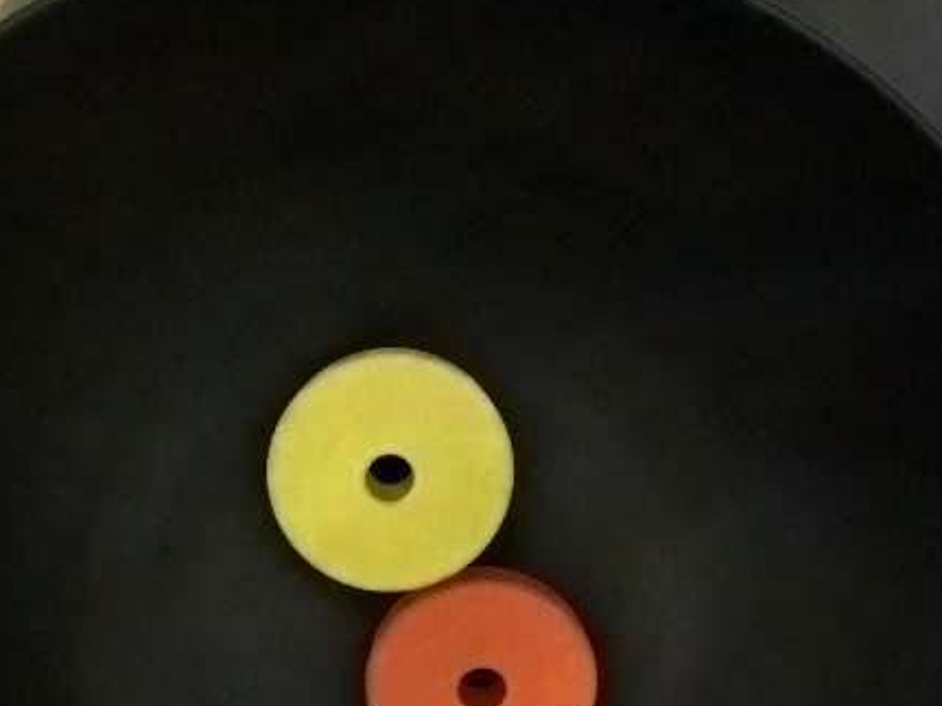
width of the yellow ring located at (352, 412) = 0.04 meters
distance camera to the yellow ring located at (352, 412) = 0.12 meters
